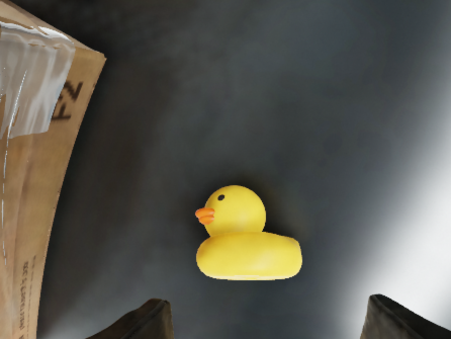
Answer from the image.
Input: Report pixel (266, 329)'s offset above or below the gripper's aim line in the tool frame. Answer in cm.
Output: 5.6cm down.
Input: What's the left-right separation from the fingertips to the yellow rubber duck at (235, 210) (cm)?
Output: 1.3cm left.
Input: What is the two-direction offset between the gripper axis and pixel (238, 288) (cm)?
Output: 1.4cm left / 2.7cm down.
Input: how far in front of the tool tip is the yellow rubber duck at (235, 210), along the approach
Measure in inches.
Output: 1.6in.
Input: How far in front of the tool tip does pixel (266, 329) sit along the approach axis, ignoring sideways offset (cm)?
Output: 6.9cm.
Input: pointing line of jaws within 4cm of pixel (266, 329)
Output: No.
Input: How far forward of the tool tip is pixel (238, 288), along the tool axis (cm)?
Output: 7.0cm.
